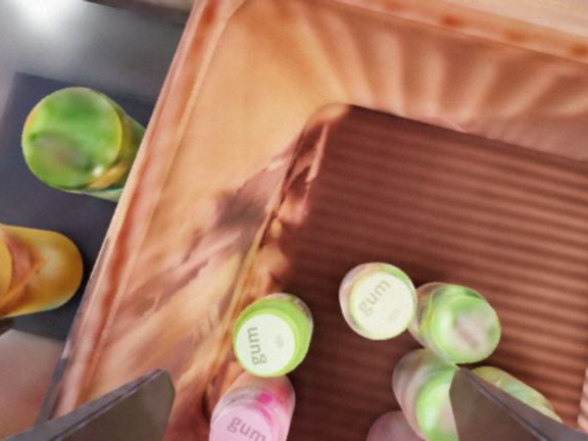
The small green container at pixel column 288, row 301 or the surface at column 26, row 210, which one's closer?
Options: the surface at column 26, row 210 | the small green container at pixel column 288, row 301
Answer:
the small green container at pixel column 288, row 301
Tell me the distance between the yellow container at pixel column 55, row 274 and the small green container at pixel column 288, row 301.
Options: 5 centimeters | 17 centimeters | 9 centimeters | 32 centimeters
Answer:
17 centimeters
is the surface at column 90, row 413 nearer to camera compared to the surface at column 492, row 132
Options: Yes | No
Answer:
Yes
